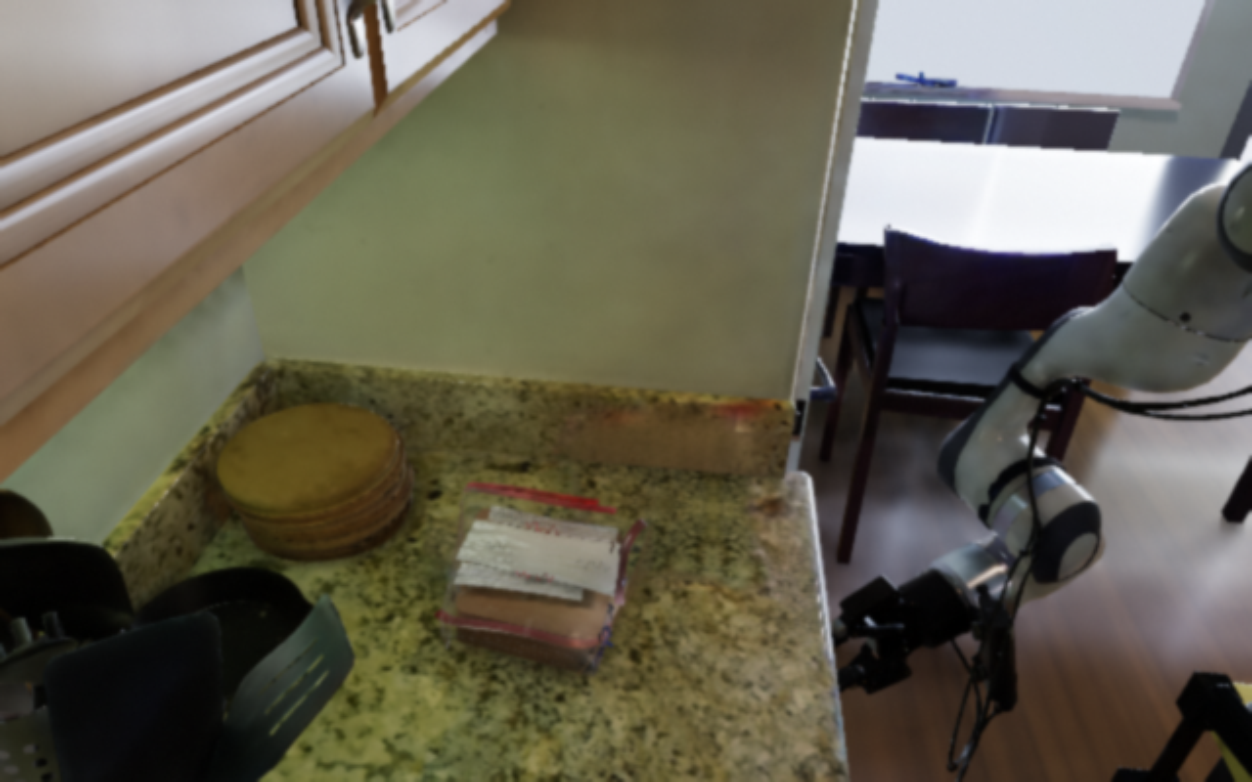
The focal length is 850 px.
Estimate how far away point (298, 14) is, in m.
0.359
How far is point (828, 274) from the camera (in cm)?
101.1
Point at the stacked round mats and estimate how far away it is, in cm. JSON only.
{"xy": [339, 462], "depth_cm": 87.2}
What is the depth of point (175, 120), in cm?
27.5
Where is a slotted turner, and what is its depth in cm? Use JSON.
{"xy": [245, 724], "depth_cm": 45.9}
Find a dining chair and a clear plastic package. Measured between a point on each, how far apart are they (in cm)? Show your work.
Dining chair: pixel (916, 335), depth ≈ 204.9 cm
Clear plastic package: pixel (527, 573), depth ≈ 76.2 cm
Difference across the image ≈ 84.7 cm
Depth difference = 204.9 - 76.2 = 128.7 cm
Straight-line distance = √(difference across the image² + depth difference²) = √(84.7² + 128.7²) = 154.1 cm
